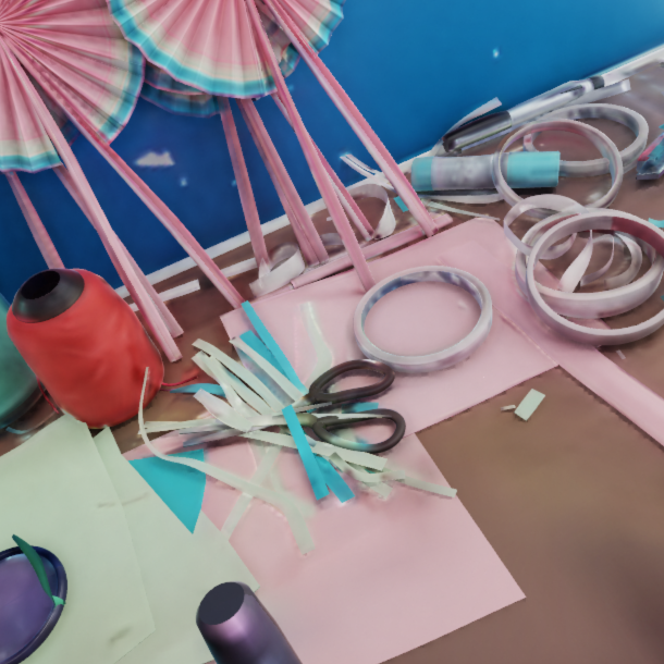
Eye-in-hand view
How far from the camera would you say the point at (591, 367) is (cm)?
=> I'd estimate 35.7 cm.
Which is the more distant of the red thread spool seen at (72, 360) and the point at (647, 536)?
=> My answer is the red thread spool seen at (72, 360).
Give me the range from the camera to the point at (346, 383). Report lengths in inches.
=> 15.3 in from the camera.
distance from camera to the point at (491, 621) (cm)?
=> 27.4 cm from the camera.
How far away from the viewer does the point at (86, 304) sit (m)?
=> Its depth is about 0.366 m.
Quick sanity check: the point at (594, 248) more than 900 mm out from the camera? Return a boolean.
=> false
